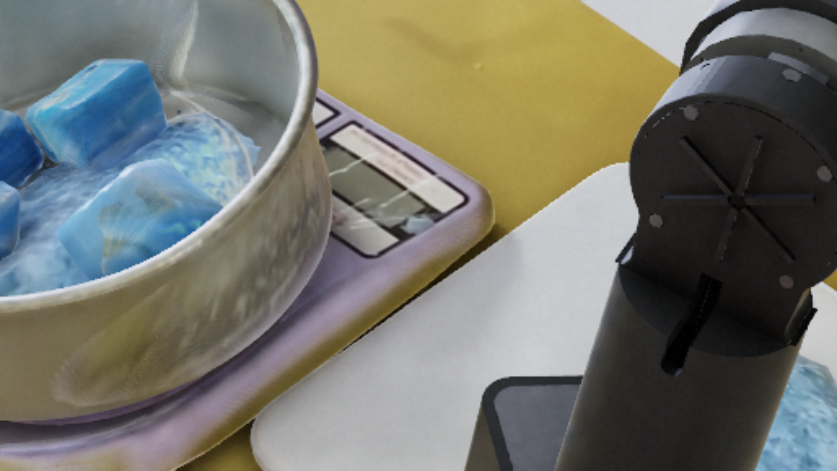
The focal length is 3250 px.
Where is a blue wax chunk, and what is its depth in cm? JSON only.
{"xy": [88, 126], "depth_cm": 120.3}
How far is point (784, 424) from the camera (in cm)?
112.9
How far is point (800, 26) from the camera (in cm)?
76.0
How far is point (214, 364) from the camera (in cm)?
114.7
